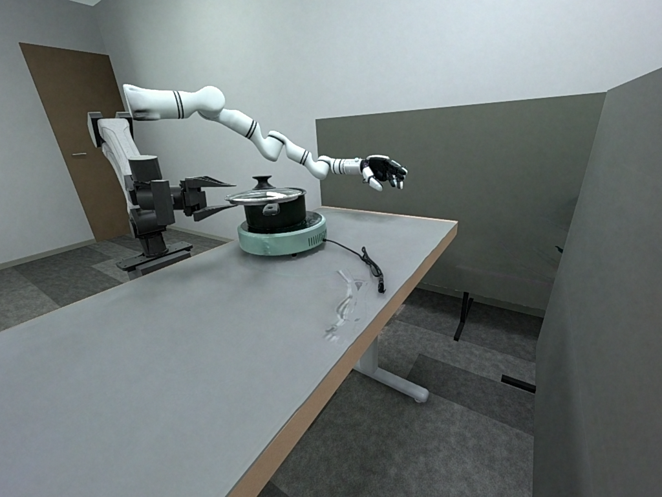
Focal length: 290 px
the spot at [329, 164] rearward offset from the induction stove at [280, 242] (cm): 41.8
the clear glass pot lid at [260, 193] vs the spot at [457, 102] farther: spot at [457, 102]
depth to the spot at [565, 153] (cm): 115.5
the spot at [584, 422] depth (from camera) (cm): 57.2
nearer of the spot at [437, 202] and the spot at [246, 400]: spot at [246, 400]
